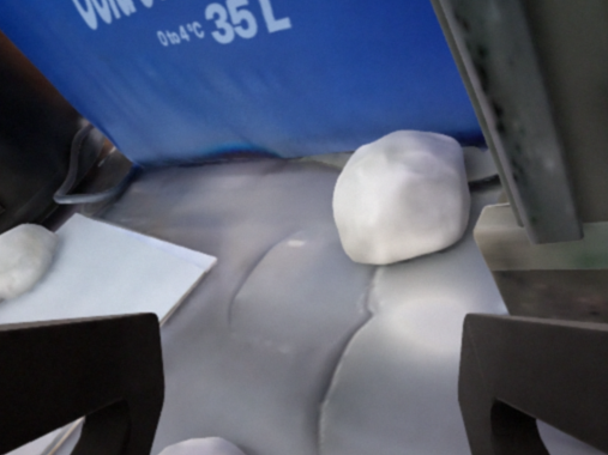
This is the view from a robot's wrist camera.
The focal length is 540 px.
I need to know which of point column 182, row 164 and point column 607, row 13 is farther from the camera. point column 182, row 164
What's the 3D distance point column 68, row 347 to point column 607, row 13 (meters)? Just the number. 0.089
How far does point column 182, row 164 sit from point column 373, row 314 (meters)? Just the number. 0.337
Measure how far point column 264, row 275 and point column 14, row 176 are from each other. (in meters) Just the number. 0.374
